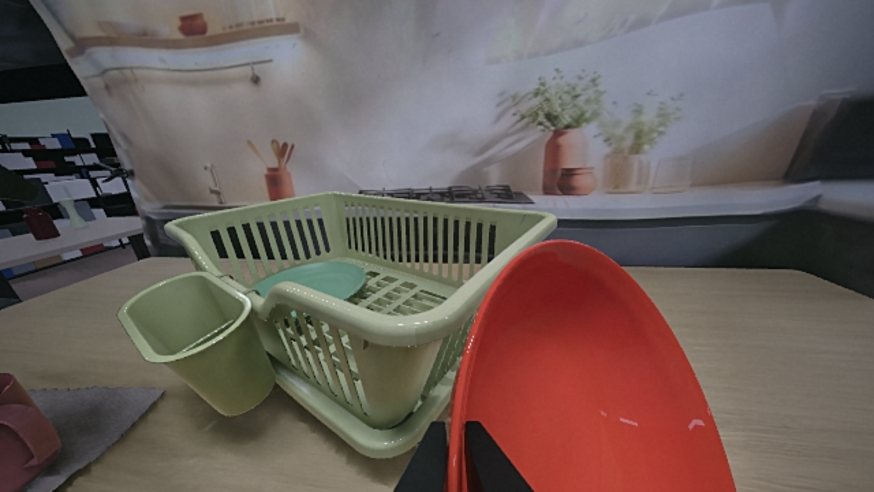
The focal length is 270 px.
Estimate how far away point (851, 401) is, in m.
0.29
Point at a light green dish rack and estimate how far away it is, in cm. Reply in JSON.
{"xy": [404, 335], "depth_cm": 13.8}
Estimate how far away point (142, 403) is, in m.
0.33
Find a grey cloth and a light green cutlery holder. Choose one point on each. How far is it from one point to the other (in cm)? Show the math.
Grey cloth: pixel (97, 428), depth ~ 30.0 cm
Light green cutlery holder: pixel (198, 332), depth ~ 29.9 cm
Difference across the image ~ 15.4 cm
Depth difference = 30.0 - 29.9 = 0.1 cm
Total distance = sqrt(difference across the image**2 + depth difference**2) = sqrt(15.4**2 + 0.1**2) = 15.4 cm
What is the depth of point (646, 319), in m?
0.14
